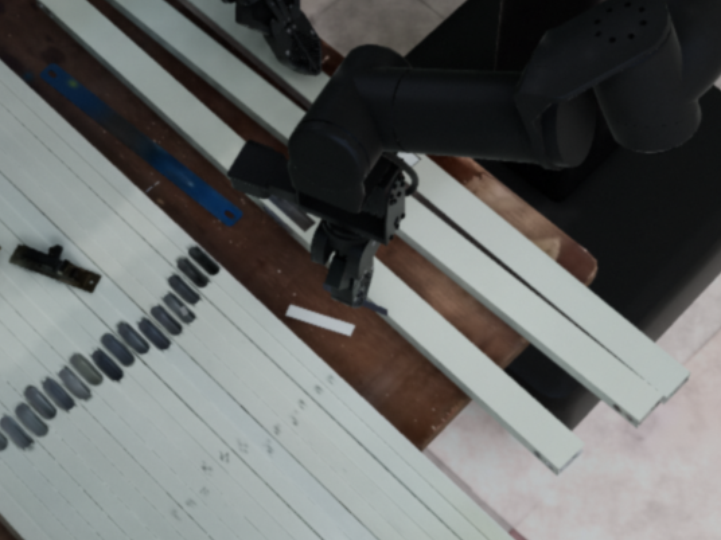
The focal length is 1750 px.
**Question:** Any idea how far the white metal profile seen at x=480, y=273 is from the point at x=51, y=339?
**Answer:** 1.5 ft

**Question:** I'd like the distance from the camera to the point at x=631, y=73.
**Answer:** 4.5 ft

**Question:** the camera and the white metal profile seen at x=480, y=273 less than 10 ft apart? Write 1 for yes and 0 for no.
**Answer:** 1

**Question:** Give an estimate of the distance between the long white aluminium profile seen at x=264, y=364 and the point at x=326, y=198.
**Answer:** 1.1 ft

